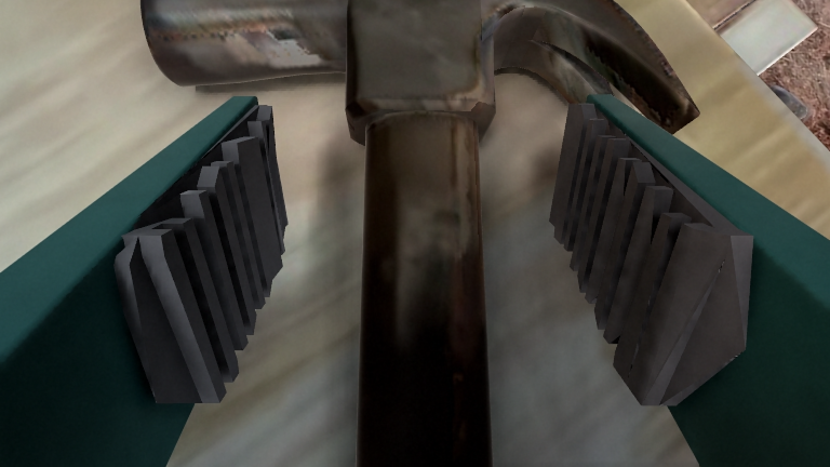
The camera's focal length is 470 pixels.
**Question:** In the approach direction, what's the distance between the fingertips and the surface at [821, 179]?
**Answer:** 54 millimeters

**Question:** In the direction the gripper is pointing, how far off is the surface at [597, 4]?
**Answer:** 40 millimeters

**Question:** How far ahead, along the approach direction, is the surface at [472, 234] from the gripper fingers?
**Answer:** 6 millimeters

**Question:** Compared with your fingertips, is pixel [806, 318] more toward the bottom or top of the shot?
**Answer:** Bottom

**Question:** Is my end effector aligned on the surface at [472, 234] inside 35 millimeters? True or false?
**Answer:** True

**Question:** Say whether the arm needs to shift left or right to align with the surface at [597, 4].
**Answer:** Right

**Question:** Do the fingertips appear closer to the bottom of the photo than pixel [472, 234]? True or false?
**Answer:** False

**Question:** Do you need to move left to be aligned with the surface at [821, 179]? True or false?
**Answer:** False

